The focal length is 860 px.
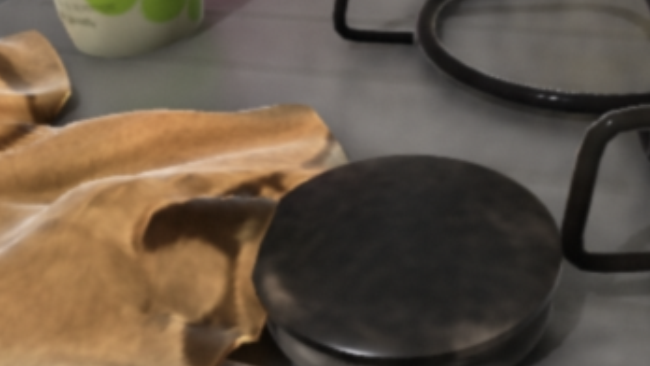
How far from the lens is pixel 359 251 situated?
0.696 ft

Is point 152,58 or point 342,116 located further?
point 152,58

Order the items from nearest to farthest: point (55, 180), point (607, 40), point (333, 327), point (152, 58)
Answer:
1. point (333, 327)
2. point (55, 180)
3. point (607, 40)
4. point (152, 58)

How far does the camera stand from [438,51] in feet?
1.048

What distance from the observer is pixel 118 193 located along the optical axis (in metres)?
0.223

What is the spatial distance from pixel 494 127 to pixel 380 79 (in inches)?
2.12

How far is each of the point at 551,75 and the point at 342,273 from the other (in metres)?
0.146

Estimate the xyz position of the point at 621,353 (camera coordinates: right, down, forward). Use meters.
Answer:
(0.070, 0.040, 0.209)

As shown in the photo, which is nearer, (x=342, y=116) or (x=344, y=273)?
(x=344, y=273)

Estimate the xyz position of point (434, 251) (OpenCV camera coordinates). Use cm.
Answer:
(2.6, 1.6, 20.9)

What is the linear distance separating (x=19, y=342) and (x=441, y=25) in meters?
0.224

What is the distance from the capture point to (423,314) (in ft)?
0.642

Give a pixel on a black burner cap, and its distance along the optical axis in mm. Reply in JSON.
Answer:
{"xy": [342, 266], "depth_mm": 209}

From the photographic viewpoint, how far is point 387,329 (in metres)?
0.193

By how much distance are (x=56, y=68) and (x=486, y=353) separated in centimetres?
24.1

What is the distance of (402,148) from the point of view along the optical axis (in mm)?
289

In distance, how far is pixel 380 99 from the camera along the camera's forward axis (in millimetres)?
315

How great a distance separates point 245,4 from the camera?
399 mm
